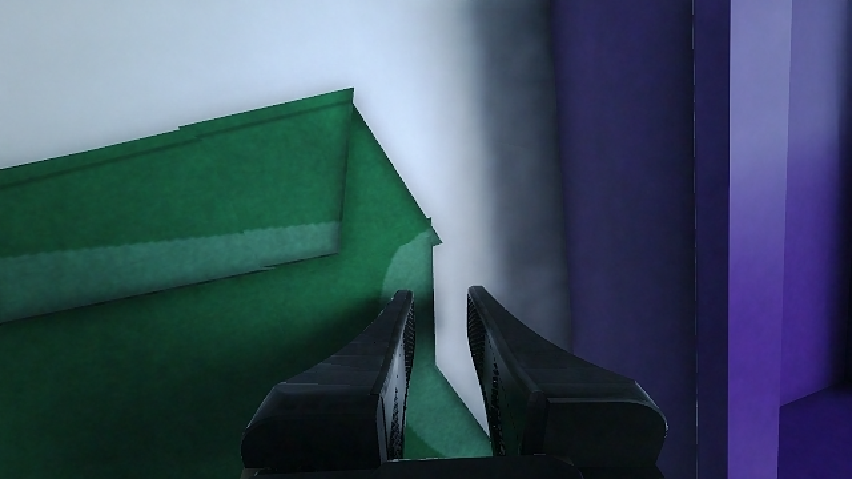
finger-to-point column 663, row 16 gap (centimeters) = 12.9
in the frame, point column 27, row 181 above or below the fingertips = above
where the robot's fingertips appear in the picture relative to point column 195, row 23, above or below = below
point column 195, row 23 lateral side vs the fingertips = left
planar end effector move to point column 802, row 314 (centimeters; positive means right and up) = 26.6, -5.4
